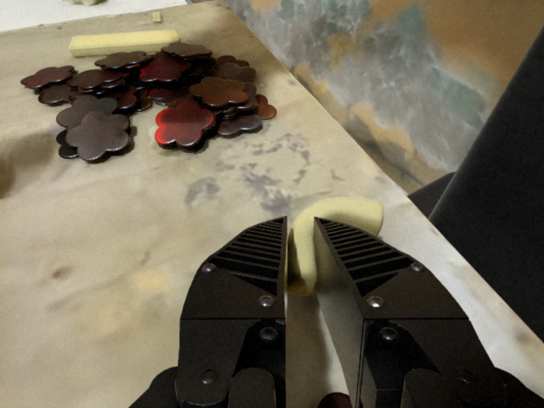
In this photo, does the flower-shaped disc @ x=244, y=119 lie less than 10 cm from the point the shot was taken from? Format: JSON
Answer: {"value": false}
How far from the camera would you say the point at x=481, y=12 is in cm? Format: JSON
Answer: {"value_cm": 63}
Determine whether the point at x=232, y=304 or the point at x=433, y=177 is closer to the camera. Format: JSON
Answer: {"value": "point at x=232, y=304"}
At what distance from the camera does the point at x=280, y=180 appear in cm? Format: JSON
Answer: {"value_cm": 20}
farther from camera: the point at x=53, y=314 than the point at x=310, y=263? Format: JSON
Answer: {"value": true}
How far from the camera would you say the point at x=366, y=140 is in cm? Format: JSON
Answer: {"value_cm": 106}
